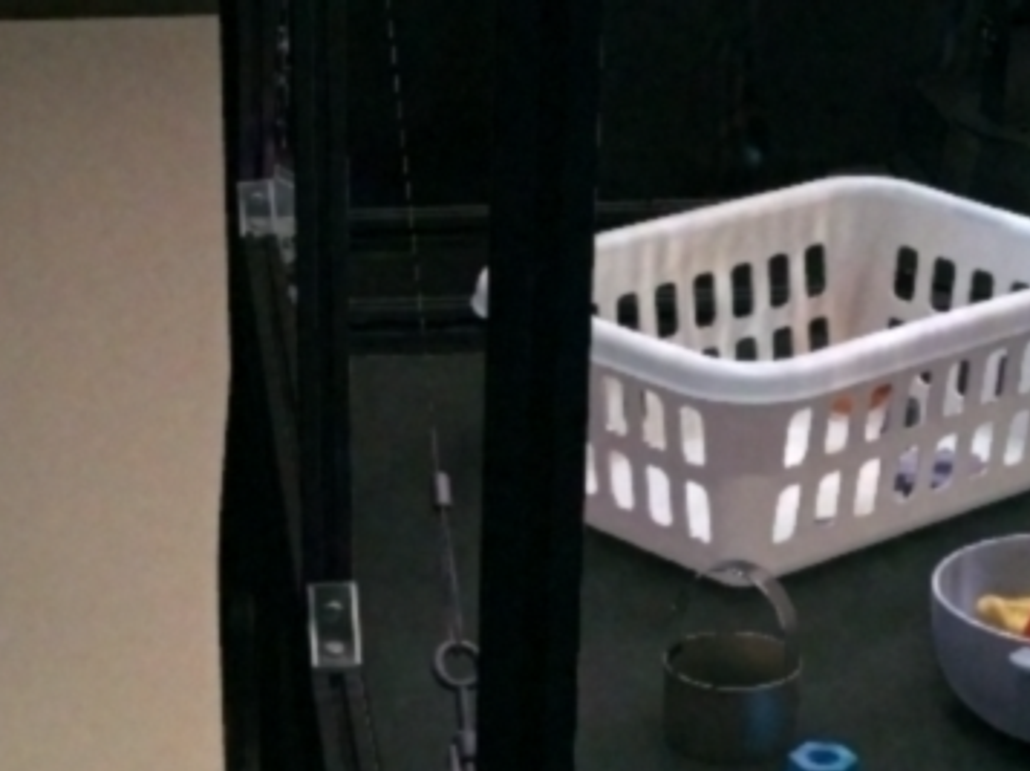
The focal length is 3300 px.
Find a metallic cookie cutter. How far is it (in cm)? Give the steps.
Position in the image: (740, 723)
Edge pixels: (732, 560), (732, 765)
Size in pixels = 765 - 560 = 205 px
True size ≈ 8.0 cm
Depth = focal length · true size / size in pixels = 3300 · 8.0 / 205 = 128.8 cm
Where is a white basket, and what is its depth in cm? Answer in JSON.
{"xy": [662, 463], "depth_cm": 145.1}
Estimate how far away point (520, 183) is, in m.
0.67
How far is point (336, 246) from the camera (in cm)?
128.6
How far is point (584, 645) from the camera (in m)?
1.40
